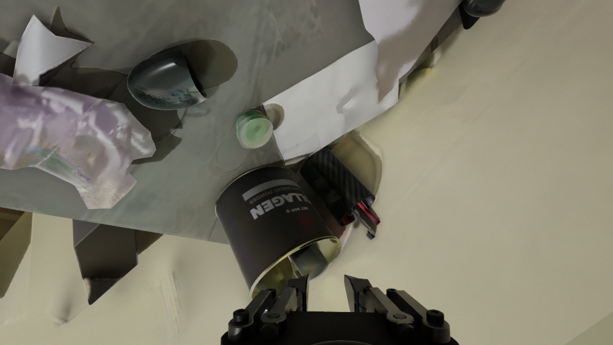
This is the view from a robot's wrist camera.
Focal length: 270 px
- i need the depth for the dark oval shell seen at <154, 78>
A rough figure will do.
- 0.21 m
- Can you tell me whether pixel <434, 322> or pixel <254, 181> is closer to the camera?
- pixel <434, 322>
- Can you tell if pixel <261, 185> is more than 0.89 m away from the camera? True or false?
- false
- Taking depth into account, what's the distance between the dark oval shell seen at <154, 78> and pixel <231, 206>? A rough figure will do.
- 0.19 m
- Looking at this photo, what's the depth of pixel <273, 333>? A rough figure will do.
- 0.10 m
